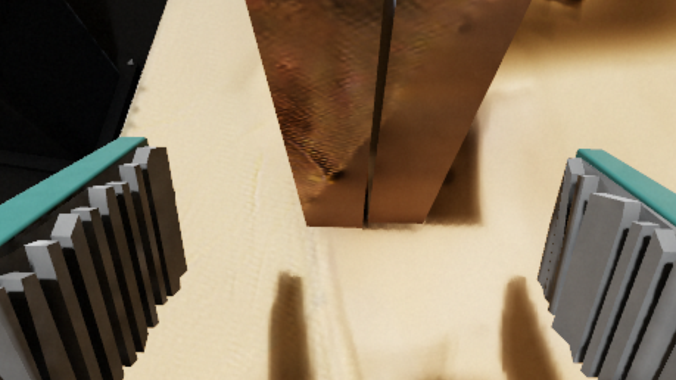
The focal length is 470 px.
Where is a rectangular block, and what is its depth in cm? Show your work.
Location: (314, 33)
Edge pixels: (261, 58), (378, 60)
Apparent size = sqrt((378 - 261)**2 + (60 - 58)**2) = 117 px
Actual size ~ 1.9 cm
Depth = focal length * actual size / apparent size = 470 * 1.9 / 117 = 7.6 cm
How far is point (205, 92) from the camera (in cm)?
17.4
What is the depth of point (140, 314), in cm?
6.5
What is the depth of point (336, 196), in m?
0.133
